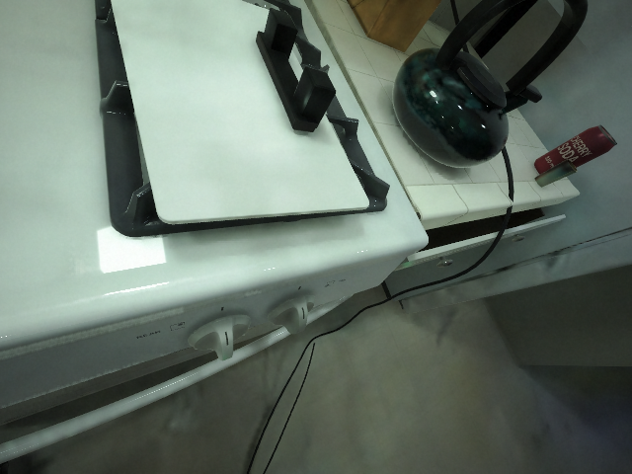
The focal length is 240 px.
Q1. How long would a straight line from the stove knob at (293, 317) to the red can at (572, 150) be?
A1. 0.724 m

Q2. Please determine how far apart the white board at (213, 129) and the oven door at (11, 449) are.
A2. 0.306 m

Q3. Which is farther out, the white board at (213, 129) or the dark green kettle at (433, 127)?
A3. the dark green kettle

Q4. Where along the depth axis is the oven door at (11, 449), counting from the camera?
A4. 0.198 m

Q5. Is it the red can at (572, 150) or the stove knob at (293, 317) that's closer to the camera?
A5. the stove knob

